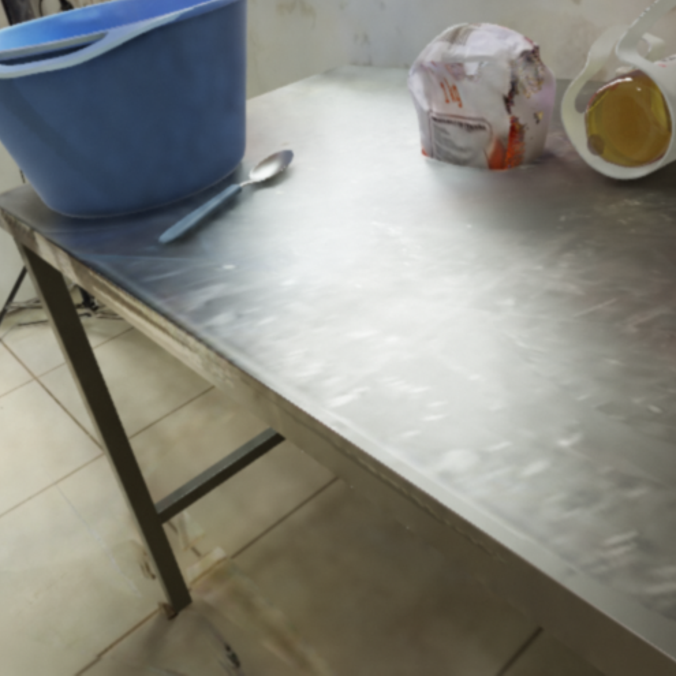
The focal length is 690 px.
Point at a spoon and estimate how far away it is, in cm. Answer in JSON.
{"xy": [269, 167], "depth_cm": 73.2}
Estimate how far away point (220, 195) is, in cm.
66.5
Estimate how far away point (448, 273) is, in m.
0.483
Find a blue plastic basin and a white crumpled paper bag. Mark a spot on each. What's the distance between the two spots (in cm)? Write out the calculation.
Blue plastic basin: at (142, 82), depth: about 61.6 cm
White crumpled paper bag: at (460, 97), depth: about 61.9 cm
Difference across the image: about 28.4 cm
Depth difference = 61.9 - 61.6 = 0.3 cm
Straight-line distance = sqrt(difference across the image^2 + depth difference^2) = sqrt(28.4^2 + 0.3^2) = 28.4 cm
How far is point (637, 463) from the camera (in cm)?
30.9
